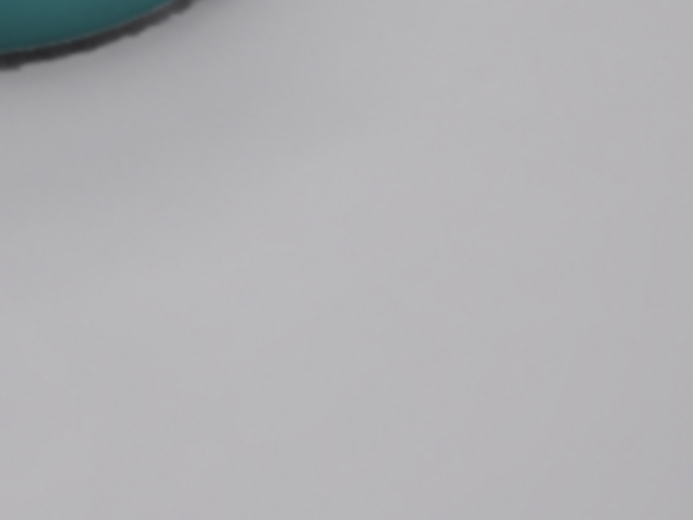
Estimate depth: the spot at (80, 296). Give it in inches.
approx. 13.2 inches

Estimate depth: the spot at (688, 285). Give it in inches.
approx. 13.7 inches

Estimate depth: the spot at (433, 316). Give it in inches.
approx. 13.3 inches

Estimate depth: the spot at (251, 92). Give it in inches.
approx. 14.3 inches

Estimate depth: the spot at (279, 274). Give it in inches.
approx. 13.4 inches

